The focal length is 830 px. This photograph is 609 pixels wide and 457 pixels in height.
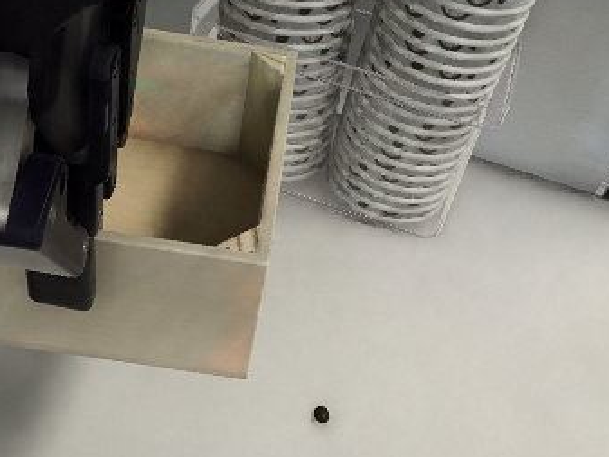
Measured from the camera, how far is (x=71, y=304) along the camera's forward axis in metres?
0.275

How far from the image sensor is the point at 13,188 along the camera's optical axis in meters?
0.180

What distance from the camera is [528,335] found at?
530mm

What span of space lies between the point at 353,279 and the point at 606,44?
23.3 centimetres

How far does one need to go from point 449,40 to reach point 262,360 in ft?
0.693

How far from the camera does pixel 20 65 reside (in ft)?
0.595

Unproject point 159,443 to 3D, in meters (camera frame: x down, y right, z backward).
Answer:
(0.112, -0.075, -0.427)

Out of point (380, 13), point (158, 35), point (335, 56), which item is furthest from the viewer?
point (335, 56)

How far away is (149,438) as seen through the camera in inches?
16.86

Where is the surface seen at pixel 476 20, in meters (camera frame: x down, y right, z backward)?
(-0.116, 0.096, -0.475)

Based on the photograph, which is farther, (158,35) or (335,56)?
(335,56)

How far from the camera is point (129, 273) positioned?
0.274 meters

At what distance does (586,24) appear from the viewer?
566 millimetres

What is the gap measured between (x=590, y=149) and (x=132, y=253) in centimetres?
44.7

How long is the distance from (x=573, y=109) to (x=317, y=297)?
0.786ft

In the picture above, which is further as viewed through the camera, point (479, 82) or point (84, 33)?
point (479, 82)

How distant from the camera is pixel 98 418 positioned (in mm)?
432

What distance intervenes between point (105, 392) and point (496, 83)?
301 mm

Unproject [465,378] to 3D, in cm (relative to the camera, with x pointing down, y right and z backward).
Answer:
(8.9, 9.5, -49.5)

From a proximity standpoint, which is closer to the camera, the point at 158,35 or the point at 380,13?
the point at 158,35

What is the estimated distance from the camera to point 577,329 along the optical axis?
21.31 inches

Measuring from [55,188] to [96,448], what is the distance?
0.882 feet

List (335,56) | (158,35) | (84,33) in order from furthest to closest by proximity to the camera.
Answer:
(335,56)
(158,35)
(84,33)
